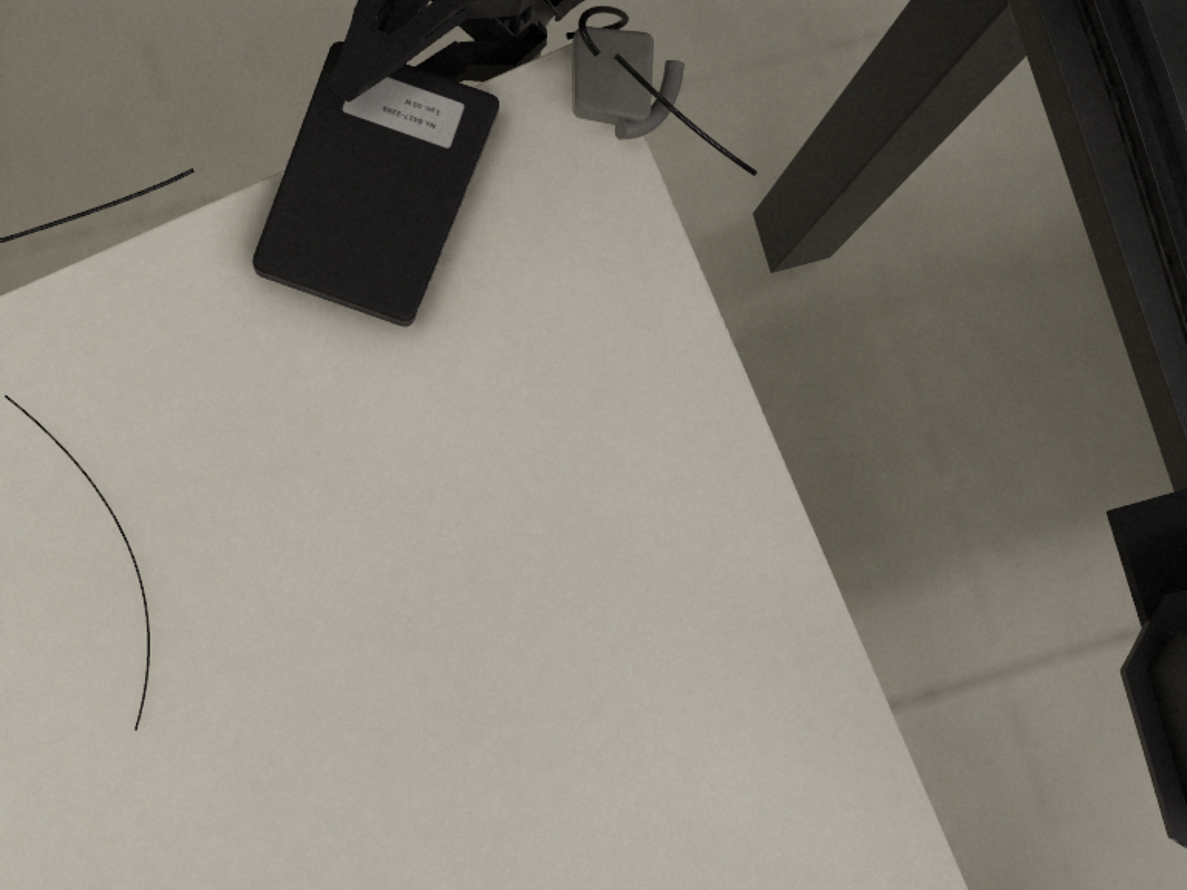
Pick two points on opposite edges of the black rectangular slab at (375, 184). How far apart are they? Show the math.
Real size ≈ 9.9 cm
Edge pixels: (332, 302), (418, 68)
Apparent size = sqrt((418 - 332)^2 + (302 - 68)^2) = 249 px
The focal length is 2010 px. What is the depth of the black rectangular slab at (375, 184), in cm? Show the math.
Distance from the camera = focal length * real size / apparent size = 2010 * 9.9 / 249 = 79.9 cm
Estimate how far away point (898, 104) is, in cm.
115.5
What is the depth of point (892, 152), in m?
1.23
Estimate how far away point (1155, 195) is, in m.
0.79
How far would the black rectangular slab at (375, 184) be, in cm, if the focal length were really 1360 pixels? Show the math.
Distance from the camera = focal length * real size / apparent size = 1360 * 9.9 / 249 = 54.1 cm
